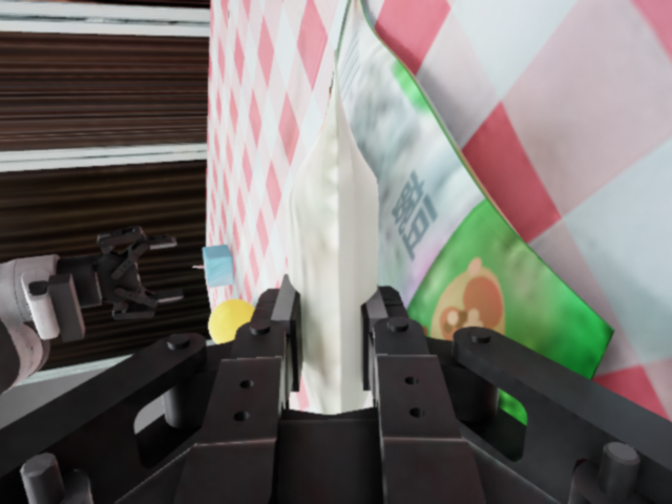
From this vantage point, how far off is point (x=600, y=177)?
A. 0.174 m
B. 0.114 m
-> B. 0.114 m
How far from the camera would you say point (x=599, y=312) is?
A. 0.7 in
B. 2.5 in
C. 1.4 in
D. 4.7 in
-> D. 4.7 in
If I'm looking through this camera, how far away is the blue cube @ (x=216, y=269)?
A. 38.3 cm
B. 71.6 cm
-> B. 71.6 cm
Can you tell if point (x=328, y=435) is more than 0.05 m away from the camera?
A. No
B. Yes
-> B. Yes
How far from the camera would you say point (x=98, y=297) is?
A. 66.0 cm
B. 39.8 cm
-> A. 66.0 cm
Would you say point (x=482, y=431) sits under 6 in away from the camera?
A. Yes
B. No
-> A. Yes
